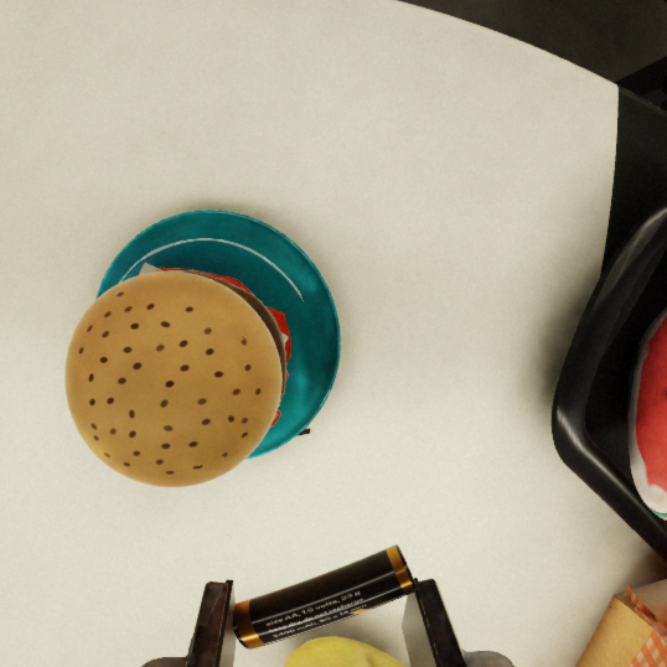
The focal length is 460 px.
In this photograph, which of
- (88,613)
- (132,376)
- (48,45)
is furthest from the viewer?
(88,613)

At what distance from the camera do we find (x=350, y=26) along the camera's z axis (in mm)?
171

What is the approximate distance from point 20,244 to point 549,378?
250mm

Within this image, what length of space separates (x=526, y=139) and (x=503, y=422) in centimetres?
13.0

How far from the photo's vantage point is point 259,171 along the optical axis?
0.176 meters

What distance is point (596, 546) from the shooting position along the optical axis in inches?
8.79

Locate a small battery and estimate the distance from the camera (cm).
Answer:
(310,614), 10.3 cm

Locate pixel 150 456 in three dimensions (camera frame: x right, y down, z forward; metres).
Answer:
(-0.049, 0.034, 0.116)

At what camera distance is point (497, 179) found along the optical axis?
7.37 inches

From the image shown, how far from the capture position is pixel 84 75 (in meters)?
0.160

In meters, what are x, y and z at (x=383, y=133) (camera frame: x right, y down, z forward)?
(0.022, -0.083, 0.179)

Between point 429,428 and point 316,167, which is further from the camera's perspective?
point 429,428

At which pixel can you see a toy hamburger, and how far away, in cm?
(216, 355), 11.7 cm

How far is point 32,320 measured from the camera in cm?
17.2

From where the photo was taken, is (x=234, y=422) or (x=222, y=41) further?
(x=222, y=41)

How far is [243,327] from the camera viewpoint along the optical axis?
124mm

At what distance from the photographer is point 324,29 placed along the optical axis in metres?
0.170

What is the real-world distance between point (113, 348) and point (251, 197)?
91 millimetres

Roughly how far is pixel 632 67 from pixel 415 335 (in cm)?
135.0
